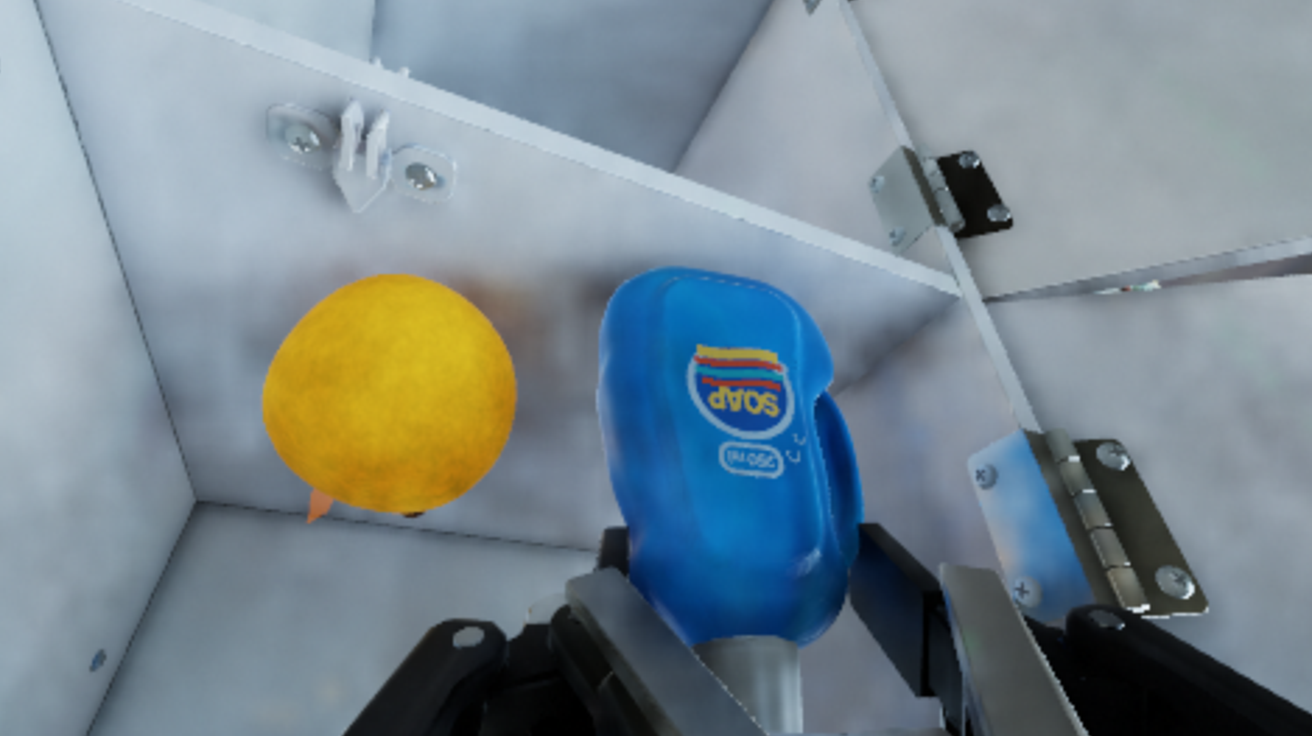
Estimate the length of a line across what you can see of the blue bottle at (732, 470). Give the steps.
Actual span ≈ 9.2 cm
Endpoints: (692, 268), (766, 634)
Apparent span = sqrt((766 - 692)^2 + (634 - 268)^2) = 373 px
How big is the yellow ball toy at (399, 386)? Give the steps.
Actual span ≈ 6.1 cm
Endpoints: (327, 495), (461, 294)
Apparent span = sqrt((461 - 327)^2 + (495 - 294)^2) = 242 px
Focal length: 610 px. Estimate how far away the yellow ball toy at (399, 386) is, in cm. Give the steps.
Depth = focal length * actual span / apparent span = 610 * 6.1 / 242 = 15.4 cm
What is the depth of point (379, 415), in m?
0.147
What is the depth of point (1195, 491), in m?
0.160
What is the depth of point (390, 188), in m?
0.157
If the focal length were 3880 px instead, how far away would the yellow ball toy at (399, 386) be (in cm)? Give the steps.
Depth = focal length * actual span / apparent span = 3880 * 6.1 / 242 = 97.8 cm
